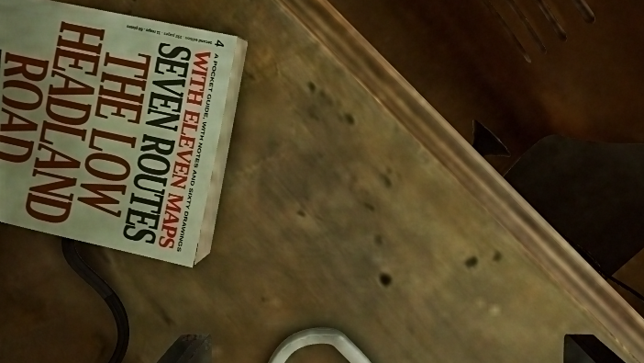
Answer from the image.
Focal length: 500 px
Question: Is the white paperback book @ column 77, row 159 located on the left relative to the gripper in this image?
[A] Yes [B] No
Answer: [A] Yes

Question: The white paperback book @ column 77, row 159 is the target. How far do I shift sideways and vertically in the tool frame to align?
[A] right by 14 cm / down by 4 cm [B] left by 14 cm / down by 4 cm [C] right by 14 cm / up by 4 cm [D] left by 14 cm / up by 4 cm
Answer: [D] left by 14 cm / up by 4 cm

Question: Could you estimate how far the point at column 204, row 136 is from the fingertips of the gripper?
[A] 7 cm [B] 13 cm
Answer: [B] 13 cm

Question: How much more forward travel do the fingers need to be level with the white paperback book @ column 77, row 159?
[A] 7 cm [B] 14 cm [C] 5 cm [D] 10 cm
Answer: [D] 10 cm

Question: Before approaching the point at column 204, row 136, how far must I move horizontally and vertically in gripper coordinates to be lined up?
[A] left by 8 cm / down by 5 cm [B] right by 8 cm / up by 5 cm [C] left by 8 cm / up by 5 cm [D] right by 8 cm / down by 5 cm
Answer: [C] left by 8 cm / up by 5 cm

